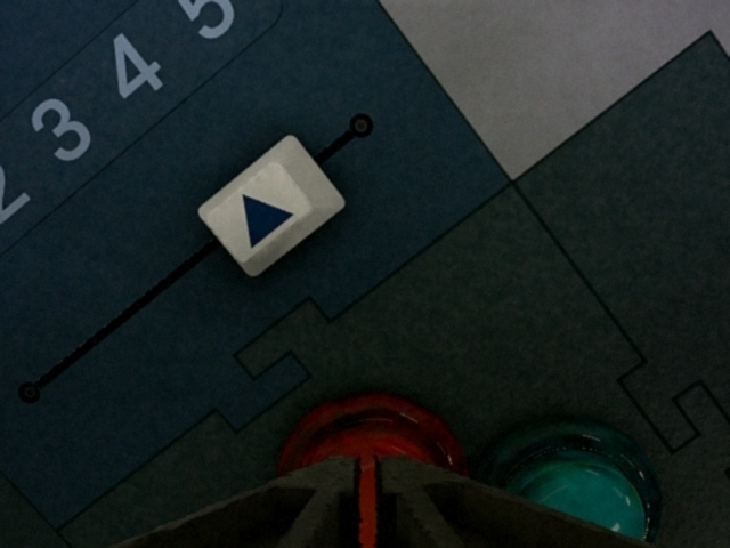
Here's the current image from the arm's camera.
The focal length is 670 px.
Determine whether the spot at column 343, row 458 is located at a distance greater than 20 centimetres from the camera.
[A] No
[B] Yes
[A]
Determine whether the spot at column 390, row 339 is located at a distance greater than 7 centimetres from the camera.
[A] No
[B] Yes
[B]
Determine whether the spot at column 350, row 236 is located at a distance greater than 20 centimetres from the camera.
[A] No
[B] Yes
[A]
